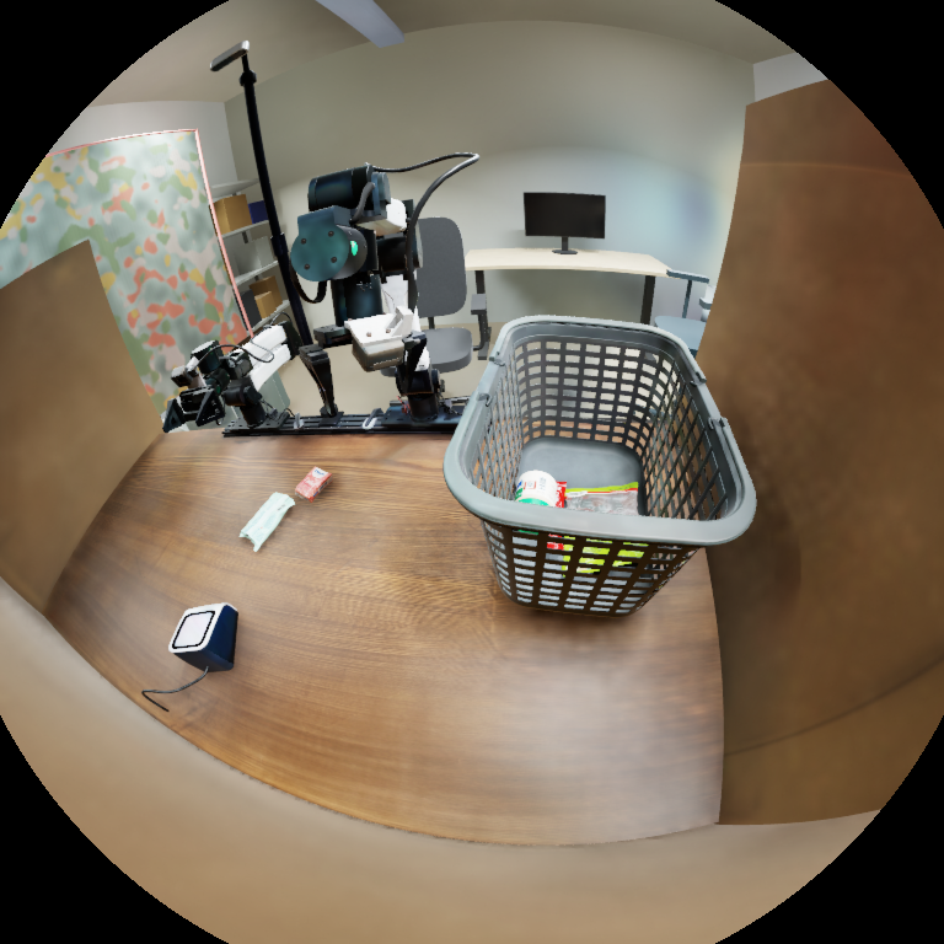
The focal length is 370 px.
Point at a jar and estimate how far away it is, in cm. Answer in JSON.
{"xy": [534, 483], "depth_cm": 56.0}
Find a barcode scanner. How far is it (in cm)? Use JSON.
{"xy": [204, 627], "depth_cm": 44.7}
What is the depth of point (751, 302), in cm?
41.9
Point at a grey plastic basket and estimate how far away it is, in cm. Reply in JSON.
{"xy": [569, 464], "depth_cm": 67.8}
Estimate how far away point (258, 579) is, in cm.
56.8
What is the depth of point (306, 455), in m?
0.812
